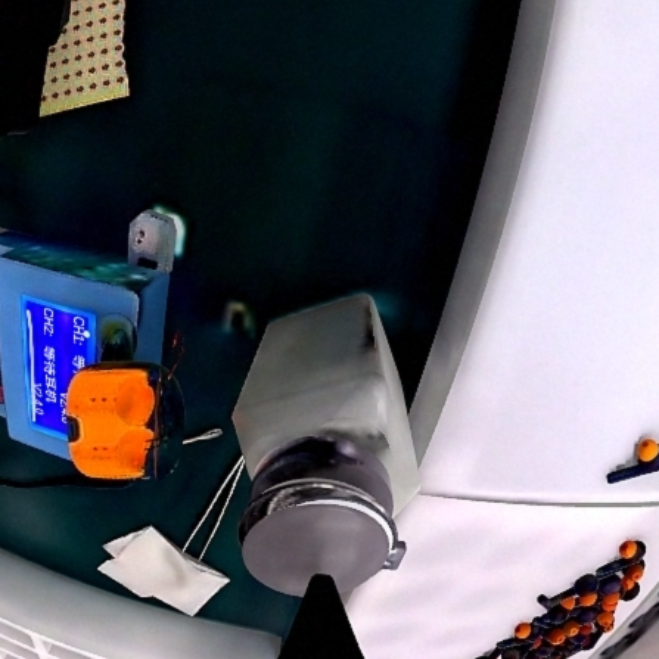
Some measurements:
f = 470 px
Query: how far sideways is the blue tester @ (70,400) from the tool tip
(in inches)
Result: left: 3.8 in
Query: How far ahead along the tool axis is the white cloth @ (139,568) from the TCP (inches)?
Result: 5.4 in
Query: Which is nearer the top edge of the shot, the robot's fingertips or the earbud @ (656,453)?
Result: the earbud @ (656,453)
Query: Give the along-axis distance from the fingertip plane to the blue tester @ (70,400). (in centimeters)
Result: 6.4 cm
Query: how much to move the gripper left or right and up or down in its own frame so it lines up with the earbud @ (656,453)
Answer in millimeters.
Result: right: 166 mm and down: 34 mm
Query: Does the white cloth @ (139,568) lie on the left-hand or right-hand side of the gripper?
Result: left
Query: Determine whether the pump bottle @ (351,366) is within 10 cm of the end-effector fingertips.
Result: yes
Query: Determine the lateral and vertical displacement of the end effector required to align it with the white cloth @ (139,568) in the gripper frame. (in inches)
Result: left: 5.4 in and down: 7.3 in
